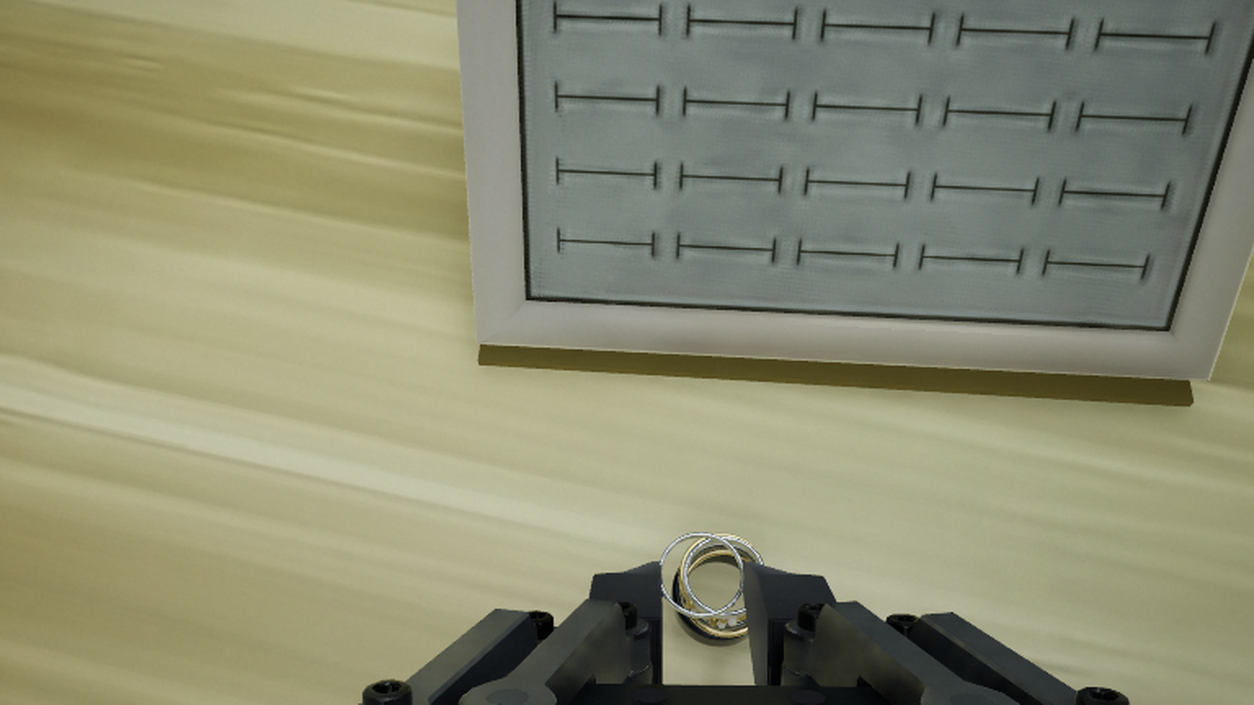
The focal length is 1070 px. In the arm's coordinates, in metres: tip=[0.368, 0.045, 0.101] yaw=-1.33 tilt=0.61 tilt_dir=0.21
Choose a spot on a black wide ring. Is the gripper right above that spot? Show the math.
Black wide ring: pixel (720, 640)
Where the gripper would land: (693, 615)
Offset right in the image ≈ 0.006 m
Offset up in the image ≈ -0.008 m
Image right, in the arm's axes = (cos(yaw), sin(yaw)) = (cos(-1.33), sin(-1.33)) = (0.238, -0.971)
Image up, in the arm's axes = (-sin(yaw), cos(yaw)) = (0.971, 0.238)
Move = offset right × image right + offset up × image up = 0.006 × (0.238, -0.971) + (-0.008) × (0.971, 0.238) = (-0.006, -0.008) m
Target = tip + move = (0.368, 0.045) + (-0.006, -0.008) = (0.362, 0.037) m
Distance to move = √((-0.006)² + (-0.008)²) = 0.010 m
Lined up (within 0.02 m)? 0.010 < 0.02, so yes
